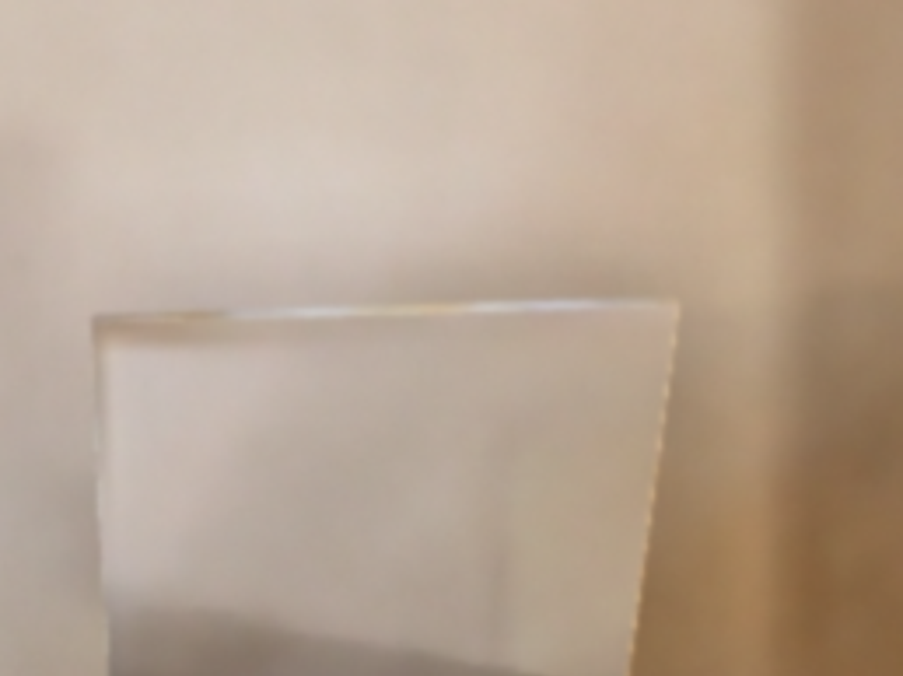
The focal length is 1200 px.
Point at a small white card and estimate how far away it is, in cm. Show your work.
Position in the image: (386, 667)
Edges: (108, 658), (630, 658)
Span in the image = 630 - 108 = 522 px
True span: about 4.1 cm
Distance = focal length * true span / span in the image = 1200 * 4.1 / 522 = 9.4 cm
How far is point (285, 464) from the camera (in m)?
0.086
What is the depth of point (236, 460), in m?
0.086
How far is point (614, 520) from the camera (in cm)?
9.1
